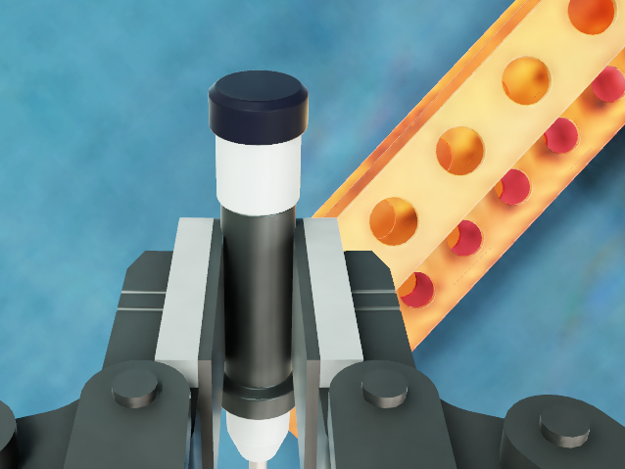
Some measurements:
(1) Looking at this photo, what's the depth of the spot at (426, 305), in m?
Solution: 0.287m
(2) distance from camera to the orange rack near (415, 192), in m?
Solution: 0.253m
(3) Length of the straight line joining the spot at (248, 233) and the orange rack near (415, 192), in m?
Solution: 0.121m
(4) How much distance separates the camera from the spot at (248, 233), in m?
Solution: 0.137m
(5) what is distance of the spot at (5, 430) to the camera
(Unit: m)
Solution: 0.103m
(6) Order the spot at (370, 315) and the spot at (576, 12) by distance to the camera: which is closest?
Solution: The spot at (370, 315)
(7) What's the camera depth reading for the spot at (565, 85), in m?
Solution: 0.254m
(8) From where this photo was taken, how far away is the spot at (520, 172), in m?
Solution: 0.320m
